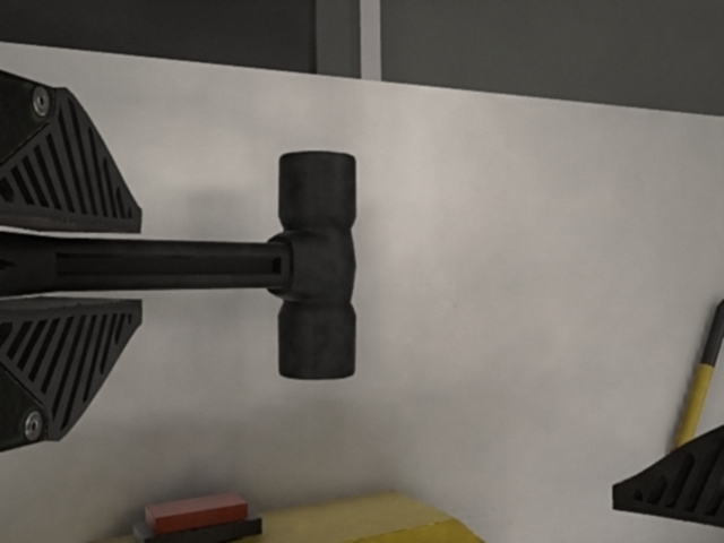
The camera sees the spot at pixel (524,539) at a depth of 34.1 centimeters.
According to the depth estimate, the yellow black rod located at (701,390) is 38.0 centimeters from the camera.
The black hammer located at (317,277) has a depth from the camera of 23.6 centimeters.
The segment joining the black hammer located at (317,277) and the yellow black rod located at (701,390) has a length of 23.2 centimeters.
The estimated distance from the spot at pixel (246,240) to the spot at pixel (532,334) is 13.3 centimeters.
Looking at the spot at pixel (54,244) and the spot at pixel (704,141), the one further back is the spot at pixel (704,141).
